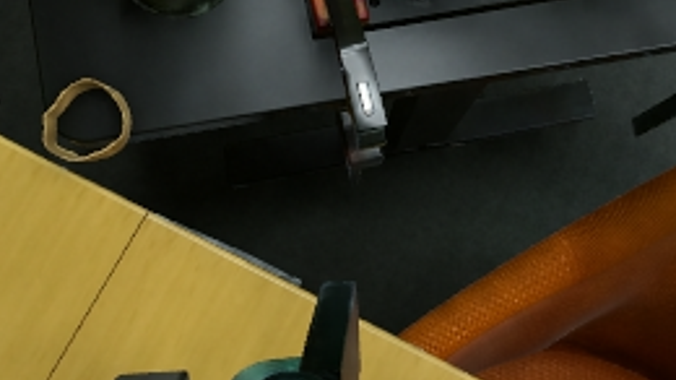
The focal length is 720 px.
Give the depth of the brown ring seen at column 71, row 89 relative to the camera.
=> ~15.6 in
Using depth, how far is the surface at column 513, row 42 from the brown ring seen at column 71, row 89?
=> ~9.6 in
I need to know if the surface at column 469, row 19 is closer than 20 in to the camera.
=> yep
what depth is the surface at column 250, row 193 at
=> ~45.3 in
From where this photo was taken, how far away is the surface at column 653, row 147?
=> ~45.7 in
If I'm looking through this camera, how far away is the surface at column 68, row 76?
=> ~16.0 in
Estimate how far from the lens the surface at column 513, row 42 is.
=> ~16.2 in
